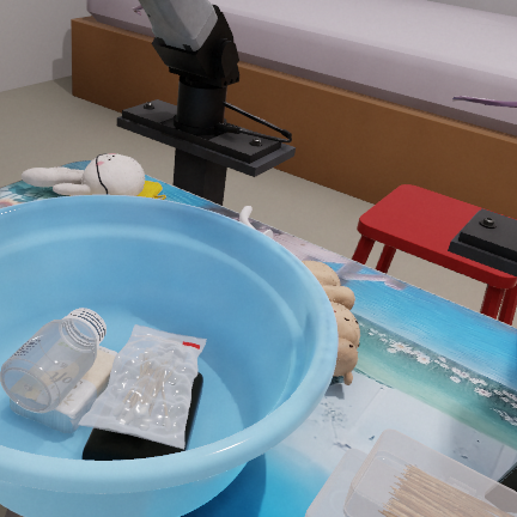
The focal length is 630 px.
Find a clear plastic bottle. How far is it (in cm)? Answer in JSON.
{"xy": [64, 364], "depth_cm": 37.7}
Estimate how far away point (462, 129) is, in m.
1.715
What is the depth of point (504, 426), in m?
0.438
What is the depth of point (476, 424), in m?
0.438
